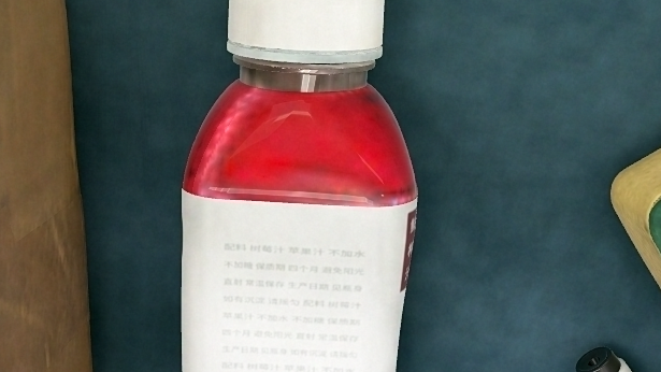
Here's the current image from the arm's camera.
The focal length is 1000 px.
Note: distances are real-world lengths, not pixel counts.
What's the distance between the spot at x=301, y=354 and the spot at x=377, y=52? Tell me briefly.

Approximately 0.081 m.

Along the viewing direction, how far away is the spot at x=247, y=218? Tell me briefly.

0.250 m, roughly.

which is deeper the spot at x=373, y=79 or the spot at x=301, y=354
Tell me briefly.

Looks like the spot at x=373, y=79.

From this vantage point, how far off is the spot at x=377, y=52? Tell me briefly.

Roughly 0.260 m.

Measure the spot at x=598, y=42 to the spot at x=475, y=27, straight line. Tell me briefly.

I get 0.036 m.

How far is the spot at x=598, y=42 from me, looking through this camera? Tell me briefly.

Approximately 0.298 m.

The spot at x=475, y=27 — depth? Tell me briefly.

0.296 m from the camera.

